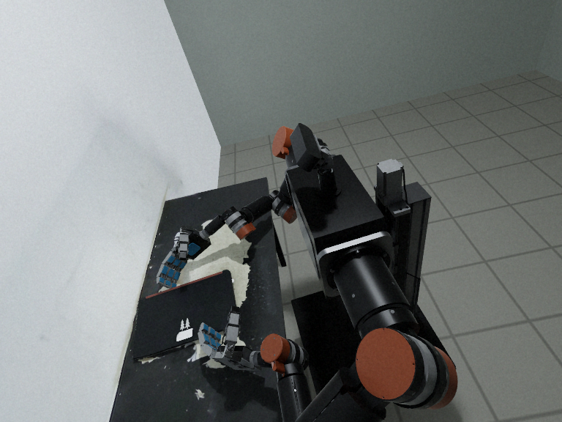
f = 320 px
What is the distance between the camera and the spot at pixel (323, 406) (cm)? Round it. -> I'd say 58 cm.
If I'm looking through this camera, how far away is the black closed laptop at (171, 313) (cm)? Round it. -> That's 126 cm.
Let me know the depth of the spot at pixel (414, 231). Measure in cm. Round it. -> Its depth is about 102 cm.
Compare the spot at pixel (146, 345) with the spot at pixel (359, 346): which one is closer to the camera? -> Should be the spot at pixel (359, 346).
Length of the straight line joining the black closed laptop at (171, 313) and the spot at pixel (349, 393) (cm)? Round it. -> I get 89 cm.
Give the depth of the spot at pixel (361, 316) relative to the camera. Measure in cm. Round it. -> That's 68 cm.
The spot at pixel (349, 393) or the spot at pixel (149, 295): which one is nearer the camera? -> That's the spot at pixel (349, 393).
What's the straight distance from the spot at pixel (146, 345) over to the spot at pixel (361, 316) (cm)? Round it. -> Somewhere around 87 cm.
